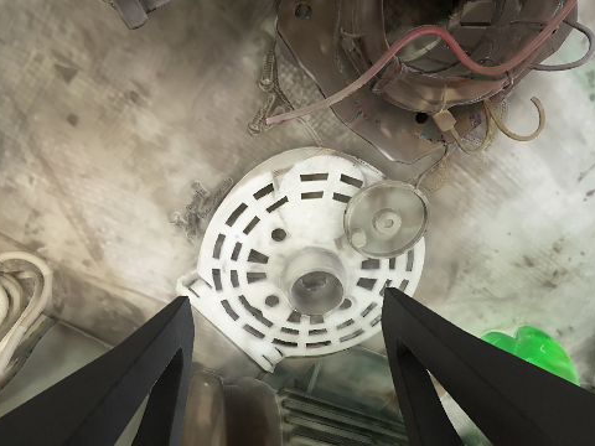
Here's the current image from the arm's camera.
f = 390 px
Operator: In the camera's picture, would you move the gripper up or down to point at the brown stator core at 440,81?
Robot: up
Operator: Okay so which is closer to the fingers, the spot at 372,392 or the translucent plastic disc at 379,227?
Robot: translucent plastic disc at 379,227
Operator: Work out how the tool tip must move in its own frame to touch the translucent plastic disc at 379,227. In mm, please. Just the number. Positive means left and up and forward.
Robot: (-50, -20, 82)
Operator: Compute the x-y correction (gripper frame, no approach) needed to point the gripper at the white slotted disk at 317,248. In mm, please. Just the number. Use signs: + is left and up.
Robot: (-20, -37)
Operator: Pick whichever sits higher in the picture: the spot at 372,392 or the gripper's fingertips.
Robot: the gripper's fingertips
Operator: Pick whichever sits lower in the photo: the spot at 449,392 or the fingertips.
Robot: the spot at 449,392
